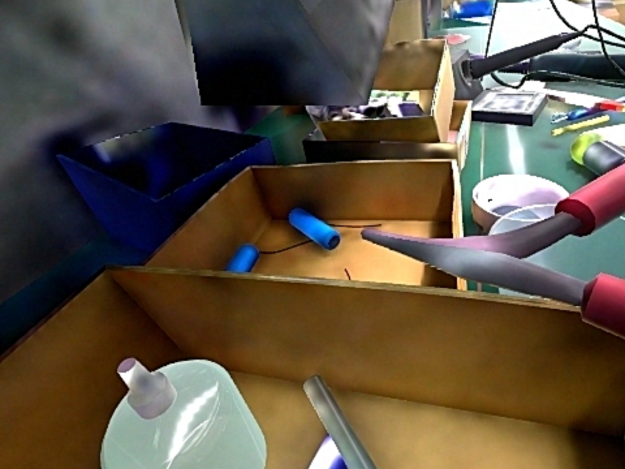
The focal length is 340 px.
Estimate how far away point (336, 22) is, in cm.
21.6
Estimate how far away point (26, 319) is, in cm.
24.8
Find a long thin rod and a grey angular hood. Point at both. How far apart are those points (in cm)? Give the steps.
Long thin rod: at (327, 401), depth ~ 13.4 cm
Grey angular hood: at (307, 37), depth ~ 20.9 cm
Gap across the image ~ 18.3 cm
Depth gap = 20.9 - 13.4 = 7.5 cm
Total distance = sqrt(gap across the image**2 + depth gap**2) = sqrt(18.3**2 + 7.5**2) = 19.8 cm
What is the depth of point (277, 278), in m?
0.142
